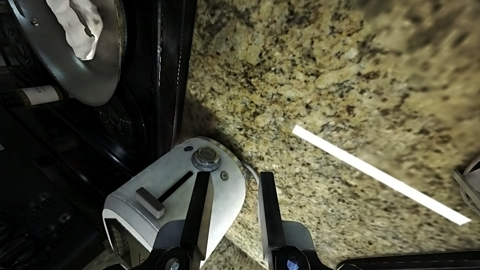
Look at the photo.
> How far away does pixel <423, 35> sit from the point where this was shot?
I'd say 0.158 meters.
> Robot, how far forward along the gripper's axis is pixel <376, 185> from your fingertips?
About 0.073 meters, forward only.
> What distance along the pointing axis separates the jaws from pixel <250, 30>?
0.207 meters from the fingertips.
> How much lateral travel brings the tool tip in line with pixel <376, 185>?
Just about 0.191 meters to the right.
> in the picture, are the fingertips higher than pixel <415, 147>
No.
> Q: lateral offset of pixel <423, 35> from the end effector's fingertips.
It comes to 0.175 meters to the right.
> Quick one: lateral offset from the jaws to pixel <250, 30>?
0.017 meters to the right, approximately.
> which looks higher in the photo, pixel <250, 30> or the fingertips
Pixel <250, 30> is higher in the photo.
